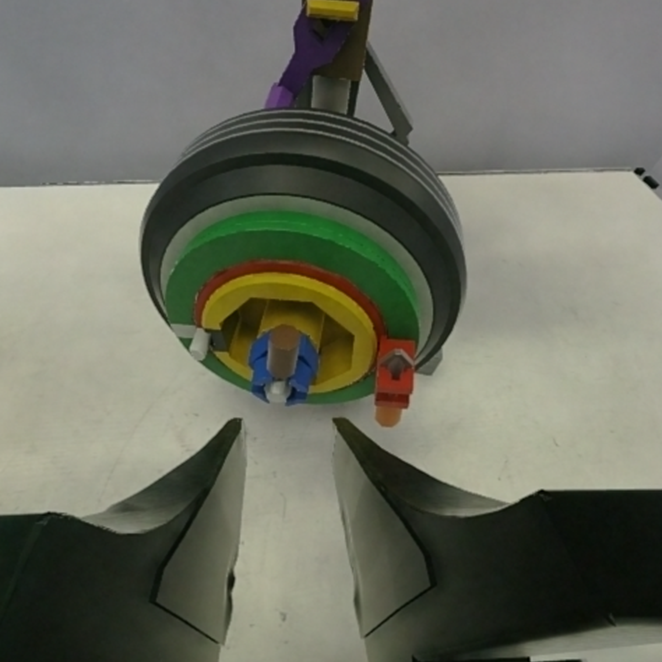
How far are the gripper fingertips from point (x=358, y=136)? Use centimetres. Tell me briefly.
Roughly 10.4 centimetres.
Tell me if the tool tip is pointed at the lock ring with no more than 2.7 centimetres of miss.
no
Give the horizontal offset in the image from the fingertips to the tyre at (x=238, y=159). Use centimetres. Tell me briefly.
Should be 1.5 centimetres to the left.
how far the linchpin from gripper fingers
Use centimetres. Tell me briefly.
Roughly 2.5 centimetres.
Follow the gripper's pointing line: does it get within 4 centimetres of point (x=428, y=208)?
no
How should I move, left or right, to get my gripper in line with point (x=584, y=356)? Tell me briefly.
I'd say right.
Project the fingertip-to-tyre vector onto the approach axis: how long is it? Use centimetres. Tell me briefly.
Estimated 7.2 centimetres.
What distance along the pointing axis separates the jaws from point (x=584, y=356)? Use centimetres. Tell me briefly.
Something like 16.7 centimetres.
